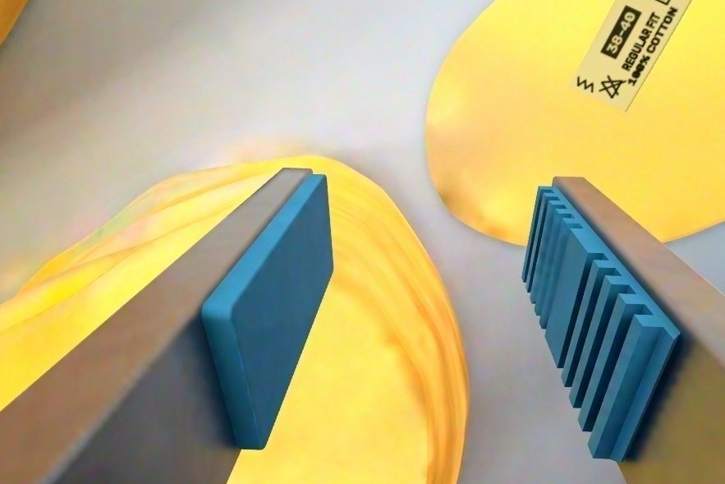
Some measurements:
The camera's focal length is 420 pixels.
> the move, not forward, that aims the claw at the point at [397, 263] in cm? Format: JSON Count right and up as positive.
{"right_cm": -0.9, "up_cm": -3.0}
> Aligning with the point at [656, 29]. Lateral correction? Vertical correction in cm? Format: JSON Positive means right and up.
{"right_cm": 8.9, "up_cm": 3.6}
> how far ahead of the gripper tips is the point at [521, 223] along its axis
[cm] Format: JSON
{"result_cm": 9.4}
> What forward advance puts the fingertips level with the point at [397, 263] in cm? Format: JSON
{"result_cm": 4.0}
> What's the left-right separation from the fingertips to the point at [521, 223] in cm? Format: JSON Count right as positive.
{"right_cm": 4.2}
> how far do I still have to push forward to be even with the point at [656, 29]
[cm] Format: JSON
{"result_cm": 11.6}
